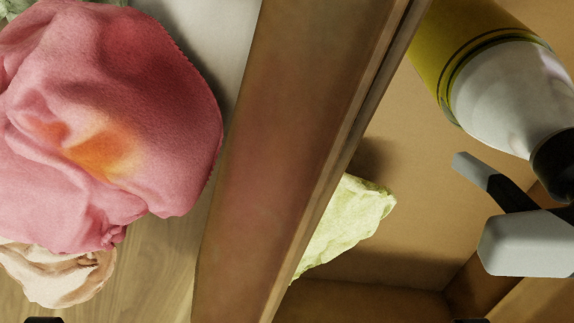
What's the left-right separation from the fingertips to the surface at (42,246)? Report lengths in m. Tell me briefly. My estimate is 0.233m to the left.
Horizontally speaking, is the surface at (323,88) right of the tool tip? yes
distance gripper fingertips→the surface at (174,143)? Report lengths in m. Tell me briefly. Around 0.243m, I'd say.
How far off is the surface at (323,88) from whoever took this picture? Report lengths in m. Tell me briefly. Roughly 0.135m from the viewpoint.
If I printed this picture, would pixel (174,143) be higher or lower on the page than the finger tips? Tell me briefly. Pixel (174,143) is higher in the picture.
